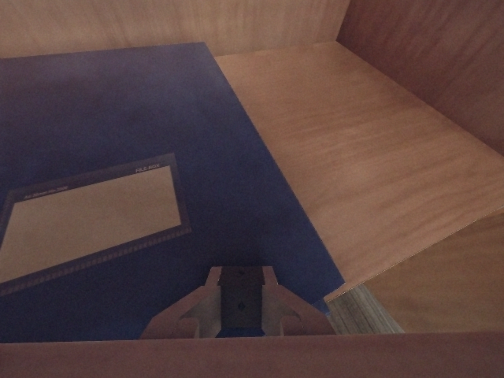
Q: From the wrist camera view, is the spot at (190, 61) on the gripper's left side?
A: Yes.
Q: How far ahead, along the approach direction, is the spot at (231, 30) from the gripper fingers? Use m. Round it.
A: 0.21
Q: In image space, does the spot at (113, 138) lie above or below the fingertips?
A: Above.
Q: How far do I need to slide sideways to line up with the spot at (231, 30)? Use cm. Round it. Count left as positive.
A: 2
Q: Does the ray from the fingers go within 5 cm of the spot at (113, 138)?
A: No.
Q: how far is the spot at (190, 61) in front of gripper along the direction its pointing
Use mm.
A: 133
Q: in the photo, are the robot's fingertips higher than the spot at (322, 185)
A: No.
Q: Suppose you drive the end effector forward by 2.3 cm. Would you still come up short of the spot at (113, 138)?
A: Yes.
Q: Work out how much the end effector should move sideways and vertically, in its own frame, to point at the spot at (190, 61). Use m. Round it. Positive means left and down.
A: [0.06, -0.19]
